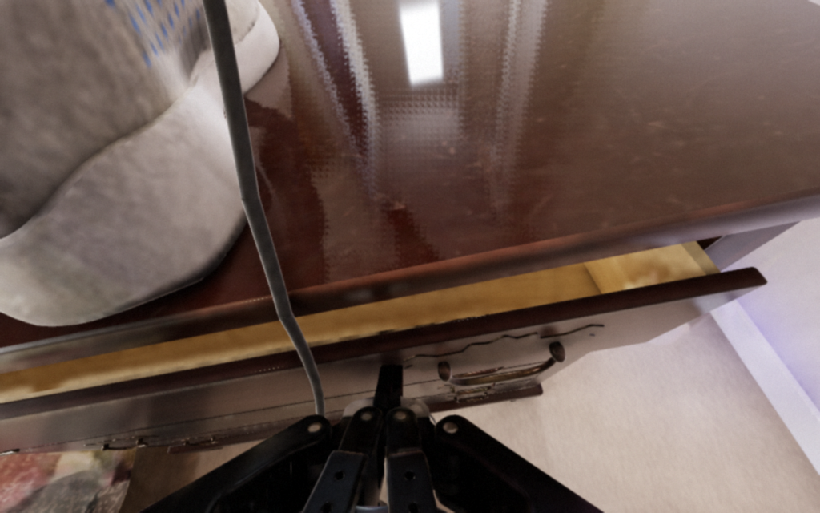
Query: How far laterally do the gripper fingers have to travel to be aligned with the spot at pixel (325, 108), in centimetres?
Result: 3.5cm to the left
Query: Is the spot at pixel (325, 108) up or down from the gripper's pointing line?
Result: up
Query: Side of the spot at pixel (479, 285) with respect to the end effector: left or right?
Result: right
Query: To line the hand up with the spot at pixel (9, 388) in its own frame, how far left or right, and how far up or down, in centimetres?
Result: 34.4cm to the left, 6.1cm down
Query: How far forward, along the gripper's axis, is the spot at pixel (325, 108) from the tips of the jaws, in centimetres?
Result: roughly 1.5cm
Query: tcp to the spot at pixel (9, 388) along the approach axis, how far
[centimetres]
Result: roughly 9.0cm
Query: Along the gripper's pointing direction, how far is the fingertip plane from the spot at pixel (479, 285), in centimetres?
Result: roughly 8.2cm
